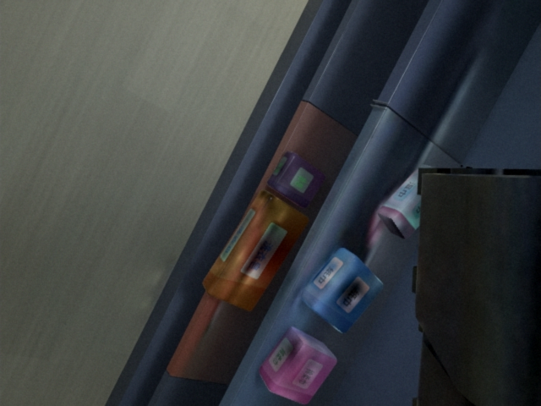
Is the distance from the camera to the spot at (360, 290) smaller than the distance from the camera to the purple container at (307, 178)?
yes
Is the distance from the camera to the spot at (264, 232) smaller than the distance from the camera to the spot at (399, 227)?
no
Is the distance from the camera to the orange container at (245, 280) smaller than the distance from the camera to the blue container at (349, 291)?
no
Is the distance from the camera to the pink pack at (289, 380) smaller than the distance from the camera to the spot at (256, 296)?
yes
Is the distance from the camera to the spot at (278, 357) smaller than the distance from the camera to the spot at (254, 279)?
yes
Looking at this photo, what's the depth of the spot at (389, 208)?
30.8 inches
